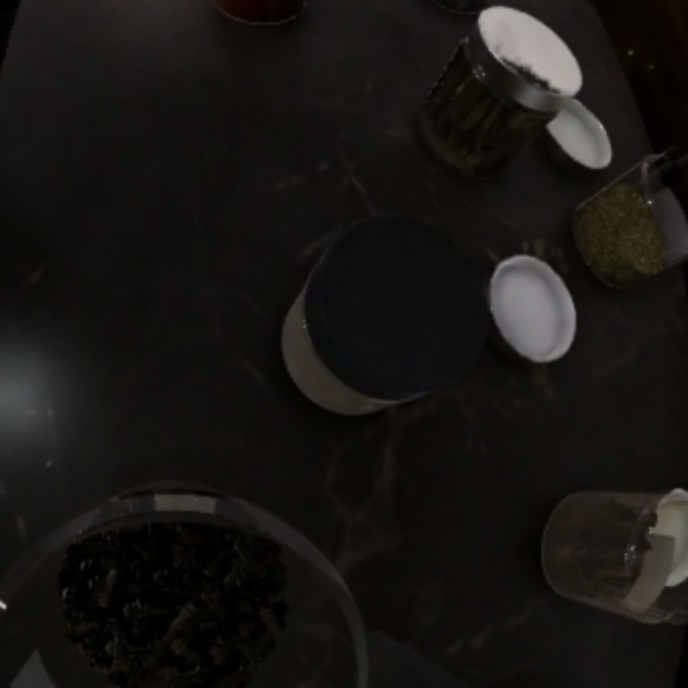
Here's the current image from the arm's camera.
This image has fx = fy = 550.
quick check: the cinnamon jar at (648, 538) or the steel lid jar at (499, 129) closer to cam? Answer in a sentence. In this photo, of the cinnamon jar at (648, 538) and the steel lid jar at (499, 129), the one closer to the camera is the cinnamon jar.
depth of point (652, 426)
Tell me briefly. Measured from the camera, point (652, 426) is 17 inches away.
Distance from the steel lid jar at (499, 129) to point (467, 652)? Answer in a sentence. distance from point (467, 652) to the steel lid jar at (499, 129) is roughly 14 inches
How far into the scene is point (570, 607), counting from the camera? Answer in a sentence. In this image, the depth of point (570, 607) is roughly 14 inches.
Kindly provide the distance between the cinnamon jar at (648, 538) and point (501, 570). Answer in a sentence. Point (501, 570) lies at a distance from the cinnamon jar at (648, 538) of about 4 inches.
